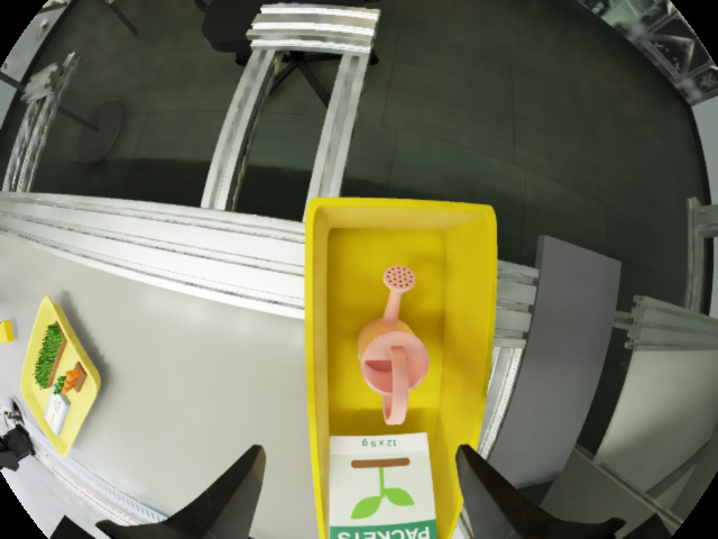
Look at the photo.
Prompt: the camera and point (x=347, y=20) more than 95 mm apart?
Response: yes

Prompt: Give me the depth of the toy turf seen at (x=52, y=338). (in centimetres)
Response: 20.7 cm

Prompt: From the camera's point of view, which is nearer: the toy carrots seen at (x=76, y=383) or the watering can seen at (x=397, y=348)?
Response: the watering can

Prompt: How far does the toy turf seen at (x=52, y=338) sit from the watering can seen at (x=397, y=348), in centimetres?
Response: 43.5 cm

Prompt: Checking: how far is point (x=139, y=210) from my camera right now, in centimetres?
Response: 25.6 cm

